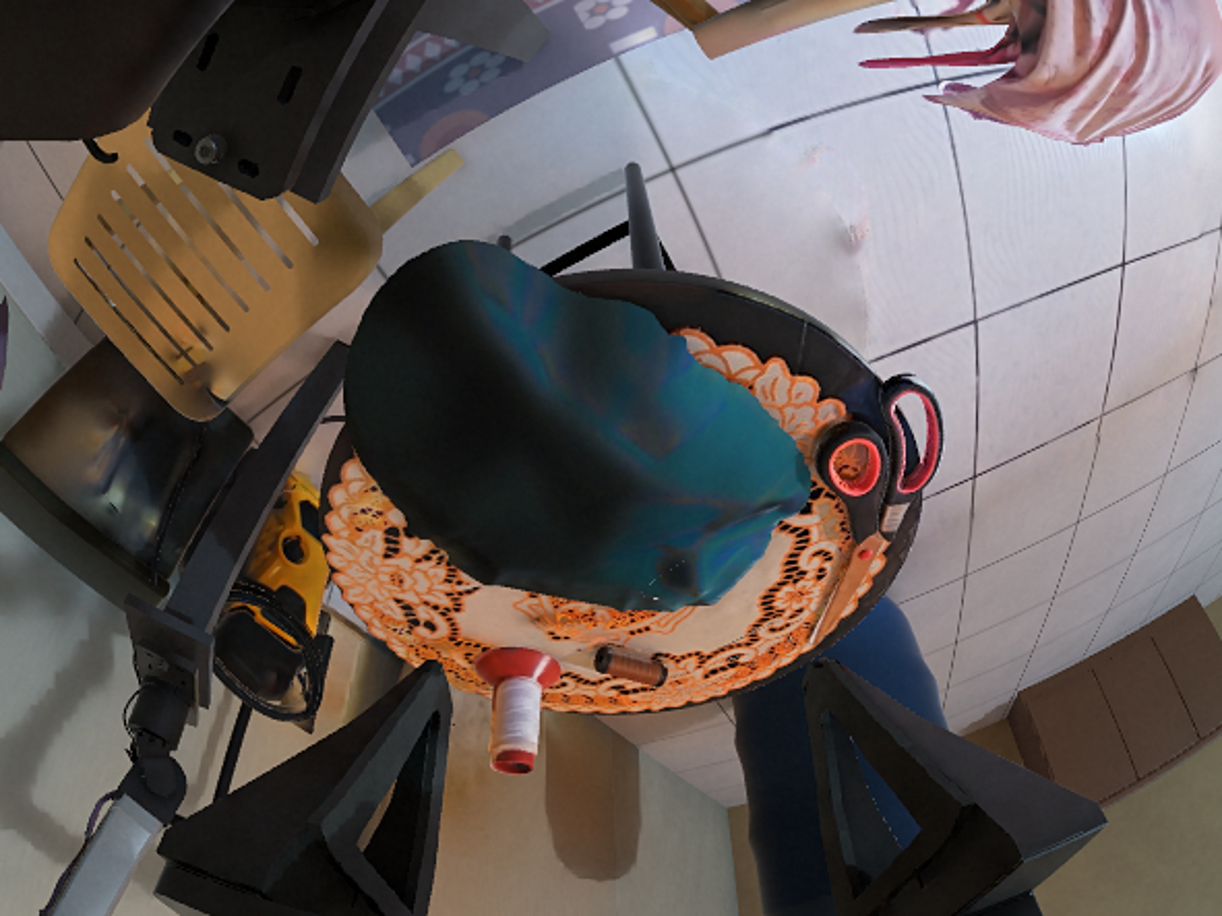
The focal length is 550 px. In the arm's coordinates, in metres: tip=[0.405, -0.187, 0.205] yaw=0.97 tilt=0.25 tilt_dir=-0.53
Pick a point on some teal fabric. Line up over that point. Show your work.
Teal fabric: at (590, 426)
Spot straight below the gripper: (610, 352)
Offset right in the image ≈ -0.009 m
Offset up in the image ≈ -0.041 m
Image right, in the arm's axes = (cos(yaw), sin(yaw)) = (cos(0.97), sin(0.97)) = (0.565, 0.825)
Image up, in the arm's axes = (-sin(yaw), cos(yaw)) = (-0.825, 0.565)
Move = offset right × image right + offset up × image up = -0.009 × (0.565, 0.825) + (-0.041) × (-0.825, 0.565) = (0.029, -0.031) m
Target = tip + move = (0.405, -0.187) + (0.029, -0.031) = (0.434, -0.218) m
Length of the move = √(0.029² + (-0.031)²) = 0.042 m
Lined up before the move (within 0.02 m)? 0.042 ≥ 0.02, so no
